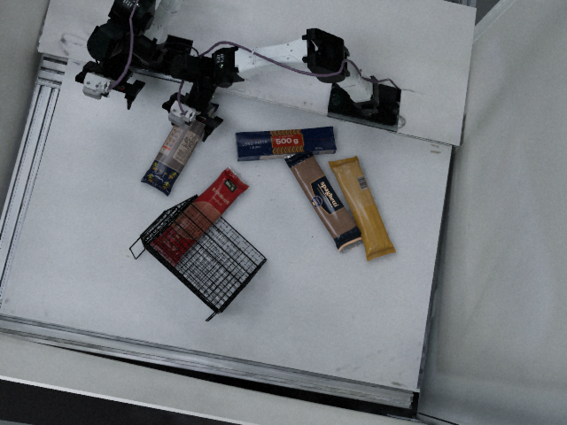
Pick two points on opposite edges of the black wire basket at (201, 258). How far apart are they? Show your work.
Physical size ≈ 25.8 cm
Edge pixels: (156, 218), (240, 292)
Apparent size = √((240 − 156)² + (292 − 218)²) = 112 px
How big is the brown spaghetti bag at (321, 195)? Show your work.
Physical size ≈ 29.7 cm
Edge pixels: (297, 154), (353, 246)
Apparent size = √((353 − 297)² + (246 − 154)²) = 108 px
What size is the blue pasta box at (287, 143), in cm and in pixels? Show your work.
Physical size ≈ 27.5 cm
Edge pixels: (235, 147), (334, 140)
Apparent size = √((334 − 235)² + (147 − 140)²) = 99 px
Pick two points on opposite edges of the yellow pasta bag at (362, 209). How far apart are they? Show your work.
Physical size ≈ 28.7 cm
Edge pixels: (343, 159), (381, 255)
Apparent size = √((381 − 343)² + (255 − 159)²) = 103 px
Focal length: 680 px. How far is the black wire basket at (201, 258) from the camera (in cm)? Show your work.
Distance = focal length × physical size ÷ apparent size = 680 × 25.8 ÷ 112 = 156.6 cm
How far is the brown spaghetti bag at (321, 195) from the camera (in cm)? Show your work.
Distance = focal length × physical size ÷ apparent size = 680 × 29.7 ÷ 108 = 187.0 cm
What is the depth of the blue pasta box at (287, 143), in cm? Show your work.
Distance = focal length × physical size ÷ apparent size = 680 × 27.5 ÷ 99 = 188.9 cm
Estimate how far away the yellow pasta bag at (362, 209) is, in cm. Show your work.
Distance = focal length × physical size ÷ apparent size = 680 × 28.7 ÷ 103 = 189.5 cm
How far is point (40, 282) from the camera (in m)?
1.721
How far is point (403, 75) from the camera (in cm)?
197.1
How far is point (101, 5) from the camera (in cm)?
187.0
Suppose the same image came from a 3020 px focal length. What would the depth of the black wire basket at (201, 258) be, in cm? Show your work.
Distance = focal length × physical size ÷ apparent size = 3020 × 25.8 ÷ 112 = 695.7 cm
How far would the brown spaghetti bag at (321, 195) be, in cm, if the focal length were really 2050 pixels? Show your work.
Distance = focal length × physical size ÷ apparent size = 2050 × 29.7 ÷ 108 = 563.8 cm
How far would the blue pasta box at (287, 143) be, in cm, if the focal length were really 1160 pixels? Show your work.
Distance = focal length × physical size ÷ apparent size = 1160 × 27.5 ÷ 99 = 322.2 cm
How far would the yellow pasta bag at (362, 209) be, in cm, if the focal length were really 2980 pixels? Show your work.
Distance = focal length × physical size ÷ apparent size = 2980 × 28.7 ÷ 103 = 830.3 cm
